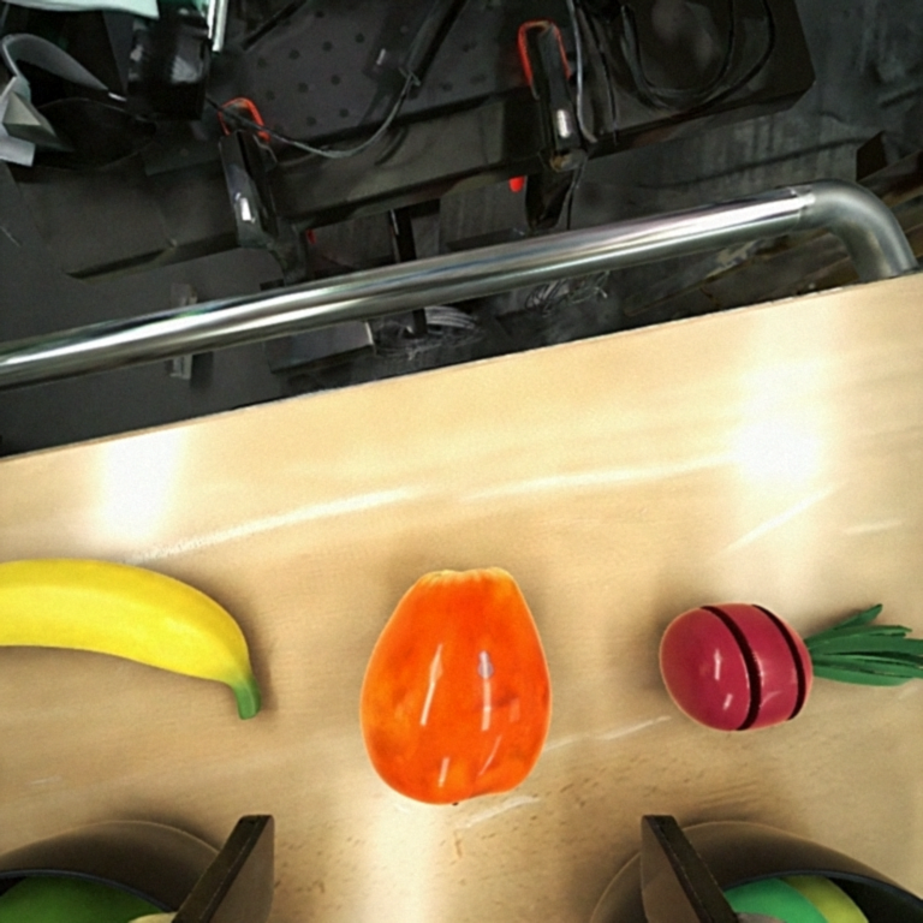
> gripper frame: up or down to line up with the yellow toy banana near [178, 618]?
up
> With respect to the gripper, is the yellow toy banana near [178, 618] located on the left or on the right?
left
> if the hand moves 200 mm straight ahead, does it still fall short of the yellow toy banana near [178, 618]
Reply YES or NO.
NO
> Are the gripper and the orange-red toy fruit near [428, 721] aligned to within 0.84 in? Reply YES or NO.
YES
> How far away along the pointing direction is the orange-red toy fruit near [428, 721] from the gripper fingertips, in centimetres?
4.6
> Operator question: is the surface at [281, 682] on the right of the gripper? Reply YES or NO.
NO
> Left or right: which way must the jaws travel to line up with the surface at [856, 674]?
right
